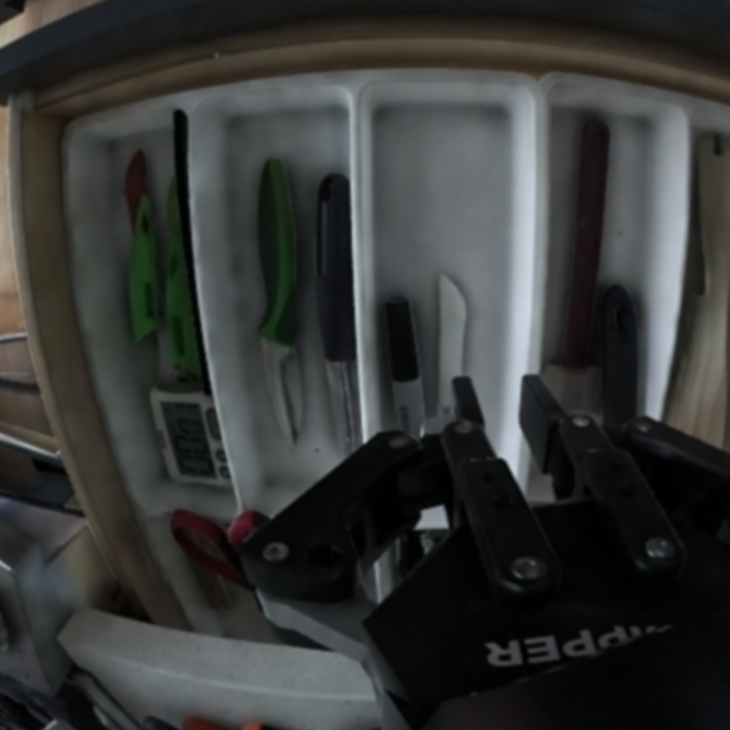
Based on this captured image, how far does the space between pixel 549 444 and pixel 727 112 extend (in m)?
0.24

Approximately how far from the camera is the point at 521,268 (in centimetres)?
23.8

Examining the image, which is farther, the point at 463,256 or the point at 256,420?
the point at 256,420

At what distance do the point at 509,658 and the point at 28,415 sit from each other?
0.63 m

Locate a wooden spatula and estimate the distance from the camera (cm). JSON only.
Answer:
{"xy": [701, 420], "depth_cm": 24.8}

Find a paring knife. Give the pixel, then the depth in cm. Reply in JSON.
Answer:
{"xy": [450, 348], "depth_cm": 28.0}

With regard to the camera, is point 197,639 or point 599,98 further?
point 197,639

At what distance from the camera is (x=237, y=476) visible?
28.9cm

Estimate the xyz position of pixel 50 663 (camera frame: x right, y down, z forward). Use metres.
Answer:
(-0.231, 0.213, 0.218)

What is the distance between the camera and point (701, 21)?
0.11m

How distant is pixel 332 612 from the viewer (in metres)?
0.08

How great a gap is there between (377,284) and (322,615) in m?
0.22

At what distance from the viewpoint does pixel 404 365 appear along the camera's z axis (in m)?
0.28

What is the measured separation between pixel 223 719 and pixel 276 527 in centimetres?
28.0

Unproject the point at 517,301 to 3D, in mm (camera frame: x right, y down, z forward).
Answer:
(88, -36, 248)

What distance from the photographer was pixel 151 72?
17.7 centimetres

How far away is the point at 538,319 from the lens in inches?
9.16

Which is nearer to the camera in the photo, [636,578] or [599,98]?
[636,578]

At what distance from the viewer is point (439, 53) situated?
184 mm

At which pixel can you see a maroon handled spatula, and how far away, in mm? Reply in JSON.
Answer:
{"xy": [569, 389], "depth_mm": 278}
